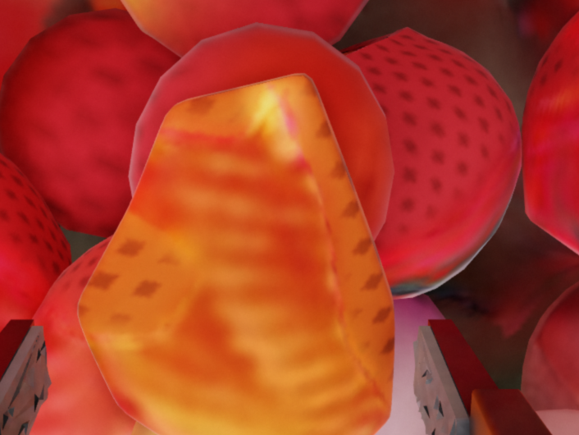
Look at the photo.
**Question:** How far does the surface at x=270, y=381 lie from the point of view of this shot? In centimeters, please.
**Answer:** Approximately 18.6 cm.

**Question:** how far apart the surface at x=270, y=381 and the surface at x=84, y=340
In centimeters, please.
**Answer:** The distance is about 5.1 cm.

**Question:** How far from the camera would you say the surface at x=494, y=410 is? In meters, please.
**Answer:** The depth is 0.144 m.

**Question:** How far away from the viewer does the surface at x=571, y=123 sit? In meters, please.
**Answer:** I'd estimate 0.237 m.

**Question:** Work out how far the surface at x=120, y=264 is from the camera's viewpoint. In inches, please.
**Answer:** Approximately 7.3 in.

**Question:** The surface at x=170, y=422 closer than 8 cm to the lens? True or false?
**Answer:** false

